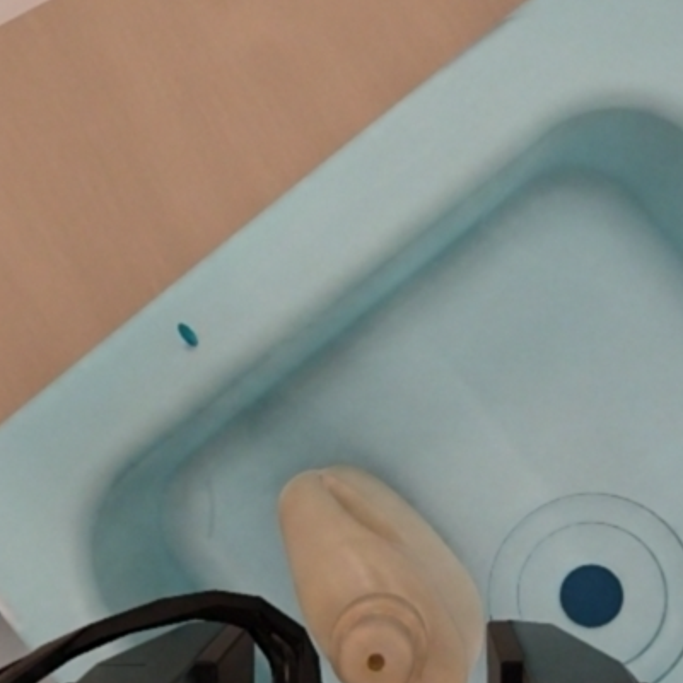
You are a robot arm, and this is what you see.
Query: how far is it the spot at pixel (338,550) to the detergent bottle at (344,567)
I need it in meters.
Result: Just about 0.004 metres.
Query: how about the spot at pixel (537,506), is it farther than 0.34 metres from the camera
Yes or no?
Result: no
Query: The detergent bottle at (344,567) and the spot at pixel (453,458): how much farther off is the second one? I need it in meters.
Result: Something like 0.075 metres.
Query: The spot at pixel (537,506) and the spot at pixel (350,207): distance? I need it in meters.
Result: Looks like 0.106 metres.
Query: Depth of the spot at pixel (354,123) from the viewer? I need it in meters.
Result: Approximately 0.312 metres.
